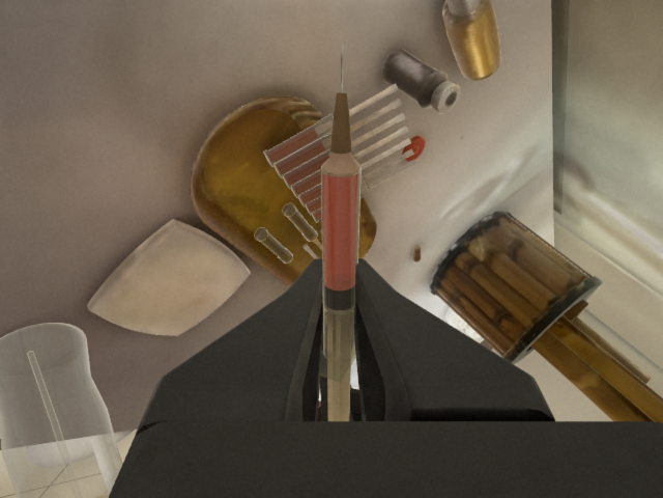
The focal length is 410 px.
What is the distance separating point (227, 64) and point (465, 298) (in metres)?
0.427

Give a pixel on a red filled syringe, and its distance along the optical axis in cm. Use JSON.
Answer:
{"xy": [344, 204], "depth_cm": 10.7}

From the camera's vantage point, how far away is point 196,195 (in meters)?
0.219

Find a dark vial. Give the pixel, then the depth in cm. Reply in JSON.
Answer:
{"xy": [420, 87], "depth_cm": 23.2}

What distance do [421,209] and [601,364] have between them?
272 millimetres

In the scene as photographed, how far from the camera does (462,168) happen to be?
15.94 inches

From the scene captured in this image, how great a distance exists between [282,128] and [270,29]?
0.173 ft

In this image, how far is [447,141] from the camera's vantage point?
0.353m

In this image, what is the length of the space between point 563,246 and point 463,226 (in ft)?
2.014

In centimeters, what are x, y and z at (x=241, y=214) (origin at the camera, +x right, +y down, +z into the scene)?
(-5.6, -2.2, 25.7)

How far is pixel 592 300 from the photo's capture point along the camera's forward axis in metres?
1.267

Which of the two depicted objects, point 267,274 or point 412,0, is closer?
point 412,0

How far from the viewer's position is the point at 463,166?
15.87 inches

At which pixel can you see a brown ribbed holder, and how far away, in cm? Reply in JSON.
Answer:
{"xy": [482, 285], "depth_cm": 50.6}

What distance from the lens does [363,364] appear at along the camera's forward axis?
0.367 ft

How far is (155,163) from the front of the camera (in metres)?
0.200

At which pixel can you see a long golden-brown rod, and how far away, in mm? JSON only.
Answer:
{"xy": [610, 369], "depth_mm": 448}

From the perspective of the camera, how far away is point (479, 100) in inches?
13.42

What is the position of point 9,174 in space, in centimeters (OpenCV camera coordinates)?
(-12.9, -3.0, 16.5)

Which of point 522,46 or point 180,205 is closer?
point 180,205

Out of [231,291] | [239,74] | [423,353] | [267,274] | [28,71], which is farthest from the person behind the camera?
[267,274]
